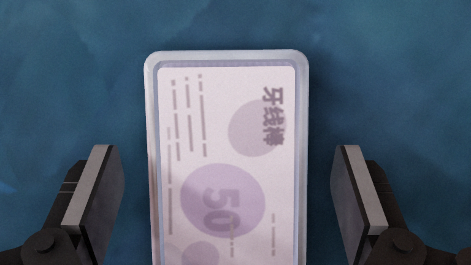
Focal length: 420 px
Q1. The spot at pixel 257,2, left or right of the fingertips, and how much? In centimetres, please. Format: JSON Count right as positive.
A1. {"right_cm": 1.2}

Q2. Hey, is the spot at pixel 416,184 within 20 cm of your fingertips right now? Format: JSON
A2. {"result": true}

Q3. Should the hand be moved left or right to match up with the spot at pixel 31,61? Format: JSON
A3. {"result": "left"}

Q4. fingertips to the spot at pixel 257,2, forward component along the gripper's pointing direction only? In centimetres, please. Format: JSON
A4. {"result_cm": 4.6}

